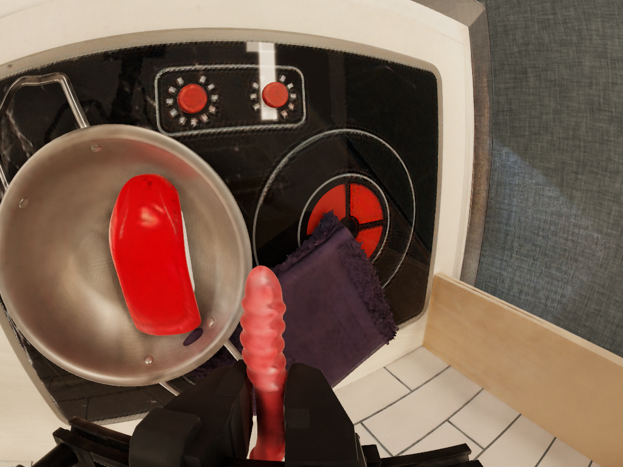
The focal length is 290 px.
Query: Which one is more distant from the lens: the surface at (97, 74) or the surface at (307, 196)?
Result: The surface at (307, 196).
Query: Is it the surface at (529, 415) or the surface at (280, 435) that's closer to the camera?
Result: The surface at (280, 435).
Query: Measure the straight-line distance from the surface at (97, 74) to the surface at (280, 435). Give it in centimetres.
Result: 14.5 centimeters.
